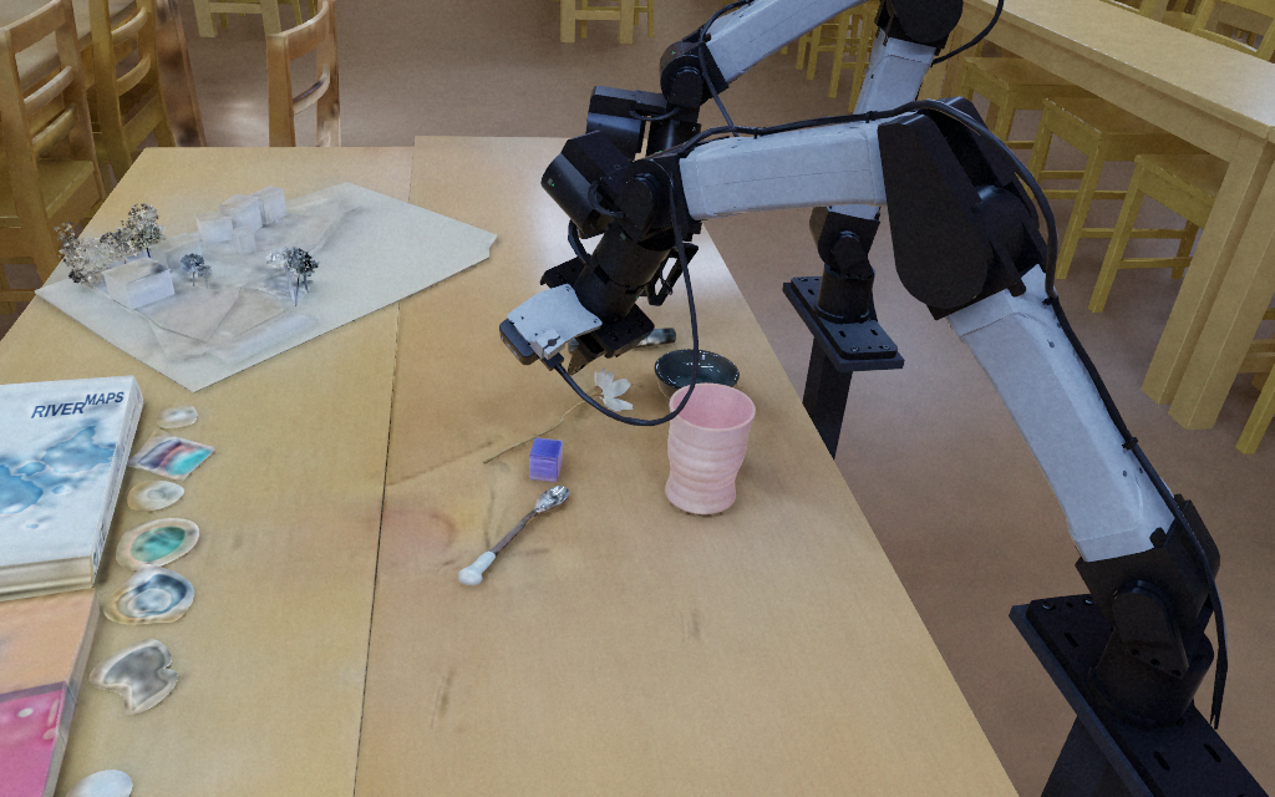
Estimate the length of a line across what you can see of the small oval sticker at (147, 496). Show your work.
Actual size: about 4.6 cm
Edges: (128, 496), (181, 496)
Size in the image = 181 - 128 = 53 px
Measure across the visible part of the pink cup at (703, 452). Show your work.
Actual size: about 12.1 cm
Edges: (690, 512), (720, 384)
Size in the image = sqrt((720 - 690)^2 + (512 - 384)^2) = 131 px
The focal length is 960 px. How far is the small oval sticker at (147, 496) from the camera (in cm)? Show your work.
Depth = focal length * actual size / size in the image = 960 * 4.6 / 53 = 83.3 cm
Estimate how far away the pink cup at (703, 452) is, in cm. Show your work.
Depth = focal length * actual size / size in the image = 960 * 12.1 / 131 = 88.7 cm
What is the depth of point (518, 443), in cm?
96.1
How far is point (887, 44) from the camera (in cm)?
99.8
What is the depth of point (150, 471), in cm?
90.0
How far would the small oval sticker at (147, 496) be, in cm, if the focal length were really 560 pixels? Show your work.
Depth = focal length * actual size / size in the image = 560 * 4.6 / 53 = 48.6 cm
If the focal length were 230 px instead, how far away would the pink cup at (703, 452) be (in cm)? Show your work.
Depth = focal length * actual size / size in the image = 230 * 12.1 / 131 = 21.2 cm
